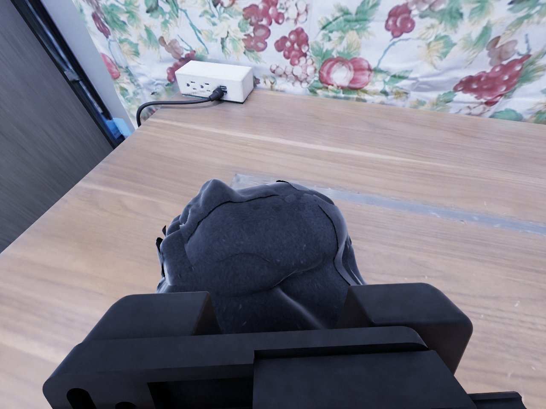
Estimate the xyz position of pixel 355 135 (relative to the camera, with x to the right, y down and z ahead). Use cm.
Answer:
(14.6, -12.2, 38.8)

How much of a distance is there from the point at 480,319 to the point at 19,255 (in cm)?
48.2

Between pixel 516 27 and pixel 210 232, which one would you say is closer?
pixel 210 232

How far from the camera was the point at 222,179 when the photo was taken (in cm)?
31.9

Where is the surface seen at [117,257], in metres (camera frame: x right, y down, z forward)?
(-0.172, 0.059, 0.244)

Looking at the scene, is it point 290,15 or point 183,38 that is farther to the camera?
point 183,38

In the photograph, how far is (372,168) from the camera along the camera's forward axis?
13.23 inches

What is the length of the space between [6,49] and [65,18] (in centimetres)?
31.4

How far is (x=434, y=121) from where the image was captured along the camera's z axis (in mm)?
418

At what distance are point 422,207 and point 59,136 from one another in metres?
1.83

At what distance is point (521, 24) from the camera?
0.32 meters

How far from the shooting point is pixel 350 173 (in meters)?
0.33

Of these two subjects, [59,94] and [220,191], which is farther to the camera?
[59,94]

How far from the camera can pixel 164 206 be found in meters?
0.29

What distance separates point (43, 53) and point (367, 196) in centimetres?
177.5

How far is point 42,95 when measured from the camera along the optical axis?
1188mm

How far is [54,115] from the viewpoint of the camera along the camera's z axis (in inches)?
49.63
